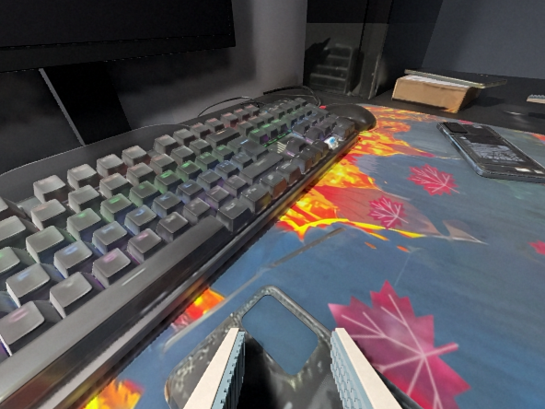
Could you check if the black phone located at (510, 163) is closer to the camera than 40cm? Yes.
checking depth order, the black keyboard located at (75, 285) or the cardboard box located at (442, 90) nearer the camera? The black keyboard.
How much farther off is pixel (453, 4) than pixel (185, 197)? Roughly 104.1cm.
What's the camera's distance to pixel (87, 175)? Roughly 16.7cm.
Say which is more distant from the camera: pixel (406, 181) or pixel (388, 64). Pixel (388, 64).
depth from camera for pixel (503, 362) Roughly 11.3cm.
